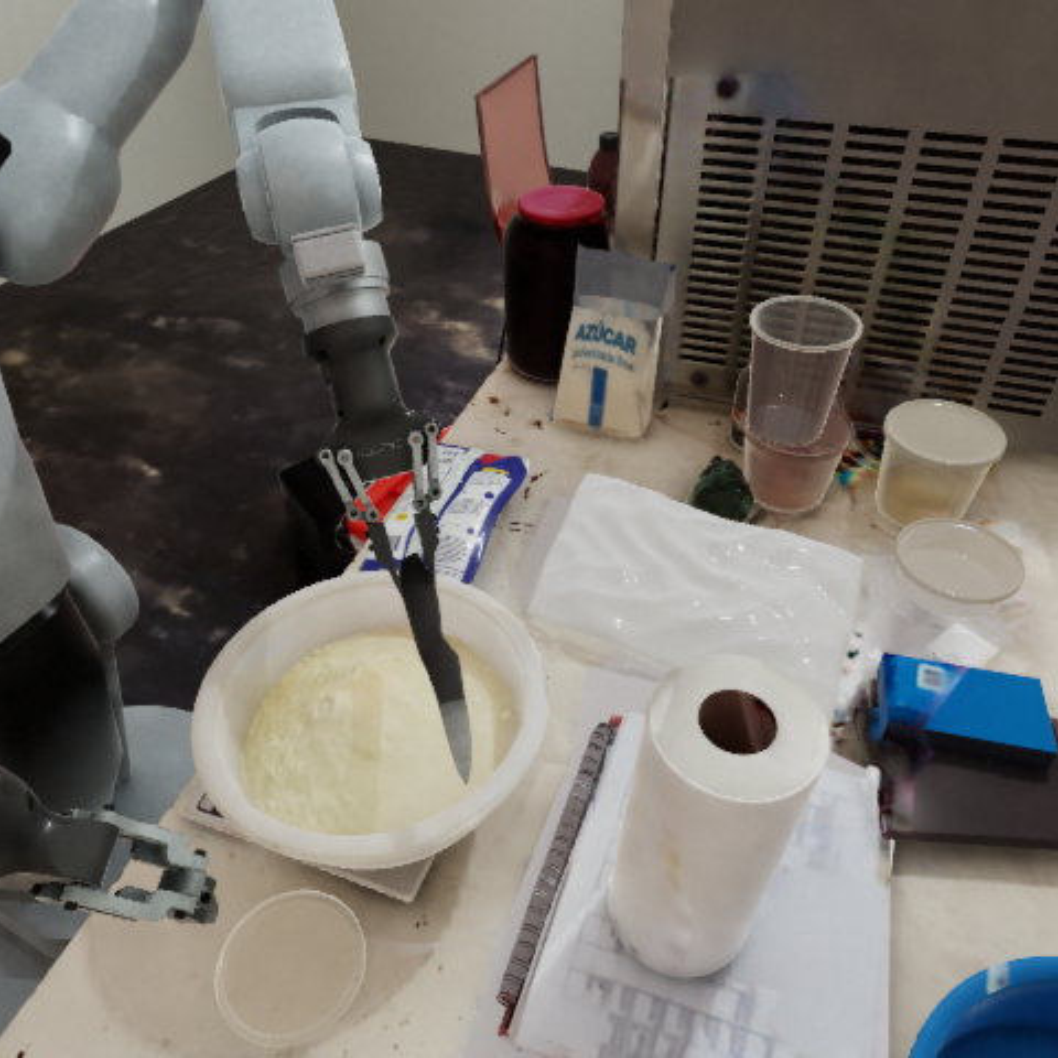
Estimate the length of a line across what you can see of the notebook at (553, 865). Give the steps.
Actual size ≈ 24.7 cm
Edge pixels: (501, 1004), (610, 716)
Apparent size = √((610 - 501)² + (1004 - 716)²) = 308 px
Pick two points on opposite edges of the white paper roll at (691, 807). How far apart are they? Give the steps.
Actual size ≈ 9.3 cm
Edge pixels: (632, 780), (785, 850)
Apparent size = √((785 - 632)² + (850 - 780)²) = 168 px
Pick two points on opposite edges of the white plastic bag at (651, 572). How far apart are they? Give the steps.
Actual size ≈ 34.0 cm
Edge pixels: (535, 531), (848, 642)
Apparent size = √((848 - 535)² + (642 - 531)²) = 332 px
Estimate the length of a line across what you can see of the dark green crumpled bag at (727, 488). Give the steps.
Actual size ≈ 6.8 cm
Edge pixels: (698, 478), (755, 499)
Apparent size = √((755 - 698)² + (499 - 478)²) = 61 px
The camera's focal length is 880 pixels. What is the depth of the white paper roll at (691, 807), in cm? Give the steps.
Distance from the camera = focal length · actual size / apparent size = 880 · 9.3 / 168 = 48.7 cm
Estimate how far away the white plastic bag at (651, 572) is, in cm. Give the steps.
Distance from the camera = focal length · actual size / apparent size = 880 · 34.0 / 332 = 90.1 cm
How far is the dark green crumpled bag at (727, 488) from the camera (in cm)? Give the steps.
Distance from the camera = focal length · actual size / apparent size = 880 · 6.8 / 61 = 98.1 cm
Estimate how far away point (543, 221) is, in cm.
106.9
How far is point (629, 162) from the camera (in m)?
0.972
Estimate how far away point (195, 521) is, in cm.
220.3
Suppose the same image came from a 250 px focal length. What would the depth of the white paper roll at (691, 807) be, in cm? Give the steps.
Distance from the camera = focal length · actual size / apparent size = 250 · 9.3 / 168 = 13.8 cm
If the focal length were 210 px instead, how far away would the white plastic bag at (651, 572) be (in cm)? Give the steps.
Distance from the camera = focal length · actual size / apparent size = 210 · 34.0 / 332 = 21.5 cm
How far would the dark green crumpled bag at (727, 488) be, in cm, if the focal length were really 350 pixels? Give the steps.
Distance from the camera = focal length · actual size / apparent size = 350 · 6.8 / 61 = 39.0 cm
